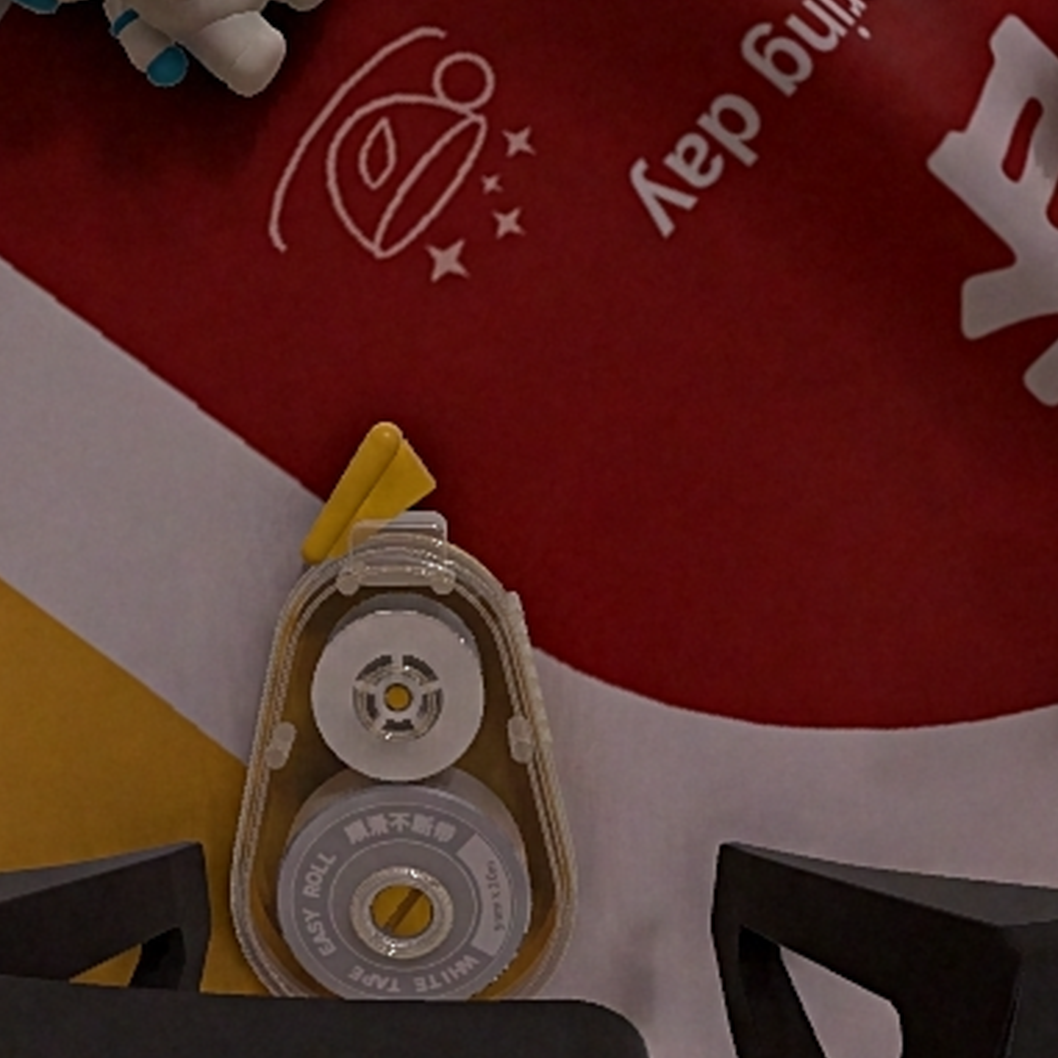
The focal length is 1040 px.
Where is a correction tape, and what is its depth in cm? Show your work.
Location: (456, 859)
Edges: (258, 710), (544, 710)
Size in the image = 544 - 258 = 286 px
Physical size ~ 3.7 cm
Distance from the camera = focal length * physical size / size in the image = 1040 * 3.7 / 286 = 13.5 cm
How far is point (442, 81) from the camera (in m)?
0.13
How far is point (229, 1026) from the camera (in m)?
0.06
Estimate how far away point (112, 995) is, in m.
0.06
